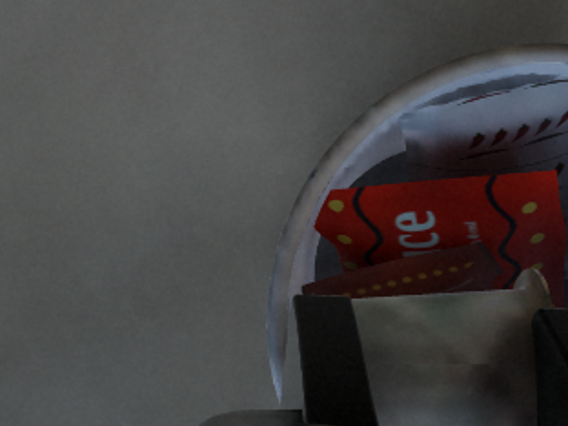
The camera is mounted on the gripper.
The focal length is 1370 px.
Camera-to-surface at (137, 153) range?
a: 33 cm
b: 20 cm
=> a
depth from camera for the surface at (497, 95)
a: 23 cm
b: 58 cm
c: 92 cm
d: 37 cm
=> a
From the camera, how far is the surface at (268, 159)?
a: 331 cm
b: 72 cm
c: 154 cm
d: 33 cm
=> d
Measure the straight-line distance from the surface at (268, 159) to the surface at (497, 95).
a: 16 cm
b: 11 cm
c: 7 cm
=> b
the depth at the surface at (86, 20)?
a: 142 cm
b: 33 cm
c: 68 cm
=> b
